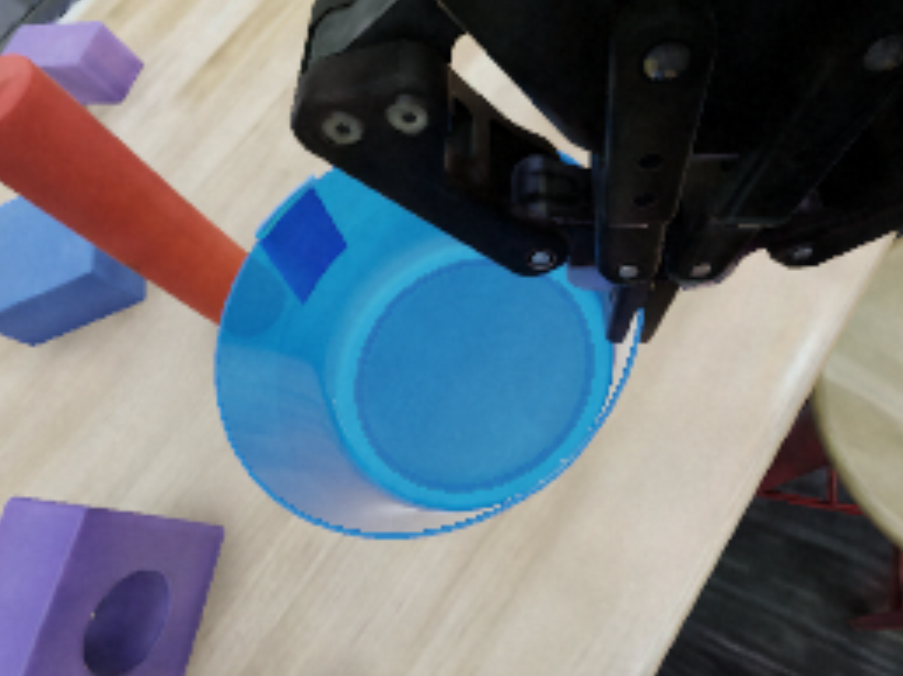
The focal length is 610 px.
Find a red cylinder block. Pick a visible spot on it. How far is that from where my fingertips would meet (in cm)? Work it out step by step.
Where the fingertips would meet: at (623, 311), depth ≈ 17.0 cm
Red cylinder block: at (117, 211), depth ≈ 22.4 cm
Ahead = object depth - fingertip depth = 22.4 - 17.0 = 5.4 cm
Right of the fingertips ≈ -17.4 cm
Down from the fingertips ≈ -3.6 cm
Total distance = sqrt(ahead^2 + right^2 + down^2) = sqrt(5.4^2 + (-17.4)^2 + (-3.6)^2) = 18.6 cm
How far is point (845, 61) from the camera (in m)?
0.072
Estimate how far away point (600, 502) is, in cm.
24.3
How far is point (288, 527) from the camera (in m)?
0.270
